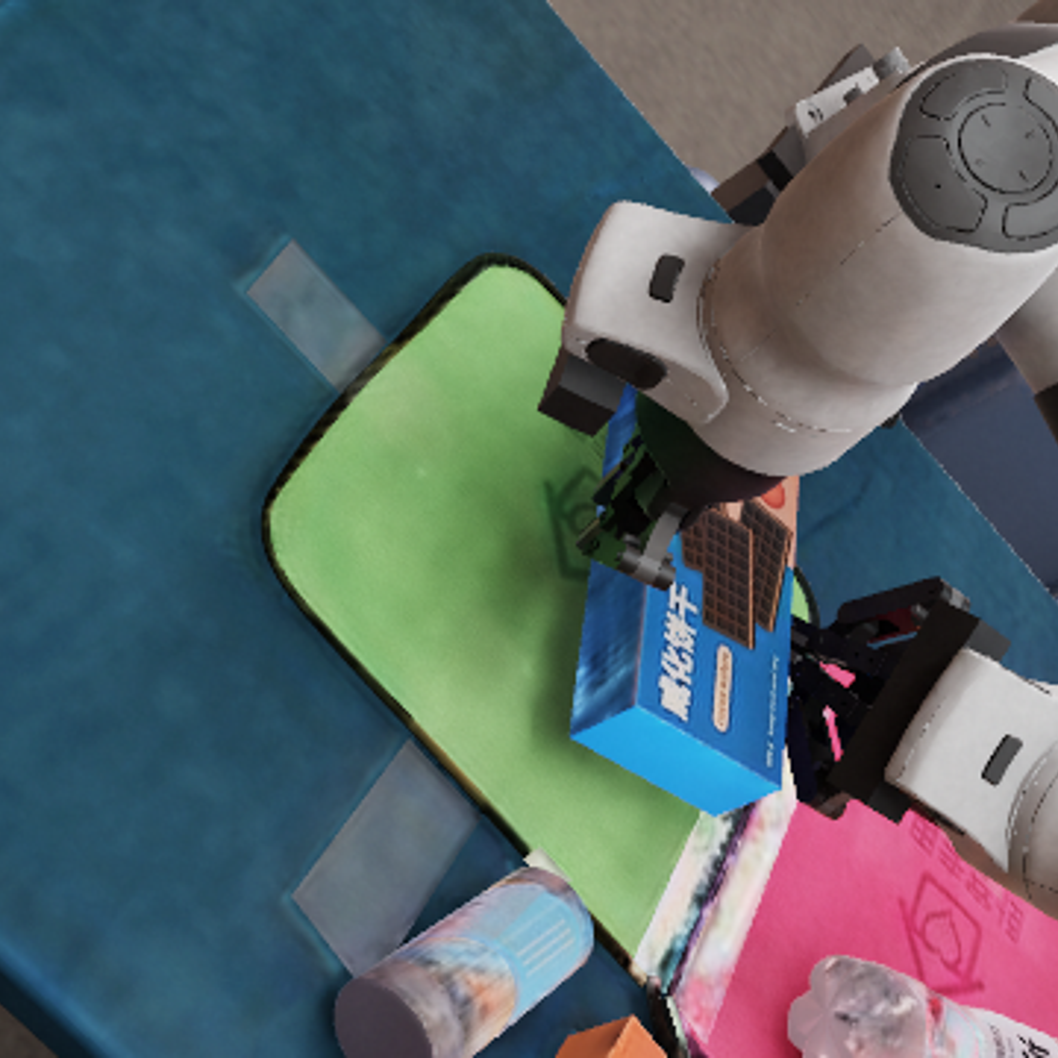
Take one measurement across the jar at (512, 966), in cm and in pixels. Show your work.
True span: about 5.1 cm
Endpoints: (467, 903), (539, 1002)
Span in pixels = sqrt((539 - 467)^2 + (1002 - 903)^2) = 122 px
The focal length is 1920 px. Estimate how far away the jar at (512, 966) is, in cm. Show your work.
Distance from the camera = focal length * true span / span in pixels = 1920 * 5.1 / 122 = 80.3 cm
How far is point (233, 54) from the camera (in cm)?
97.6
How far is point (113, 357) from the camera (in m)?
0.844
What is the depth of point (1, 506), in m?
0.775
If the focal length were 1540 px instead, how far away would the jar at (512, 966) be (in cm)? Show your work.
Distance from the camera = focal length * true span / span in pixels = 1540 * 5.1 / 122 = 64.4 cm
